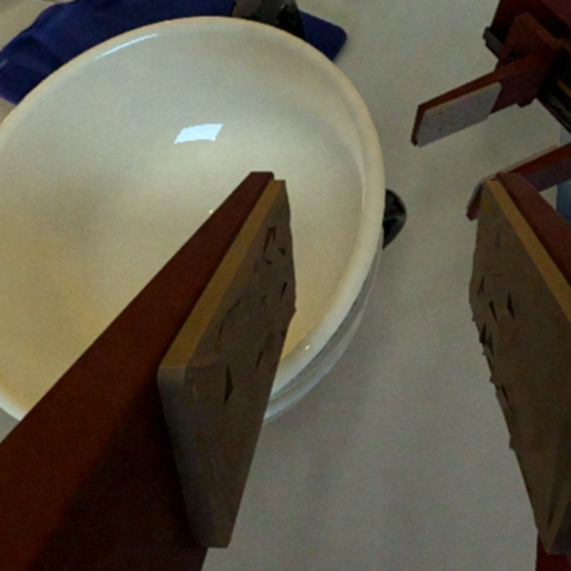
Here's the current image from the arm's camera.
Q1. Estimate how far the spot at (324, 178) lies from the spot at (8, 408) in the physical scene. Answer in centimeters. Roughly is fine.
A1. 9

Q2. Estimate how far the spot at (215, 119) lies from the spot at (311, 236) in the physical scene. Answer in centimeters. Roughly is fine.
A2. 5

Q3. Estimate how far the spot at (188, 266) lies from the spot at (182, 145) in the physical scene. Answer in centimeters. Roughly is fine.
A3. 12

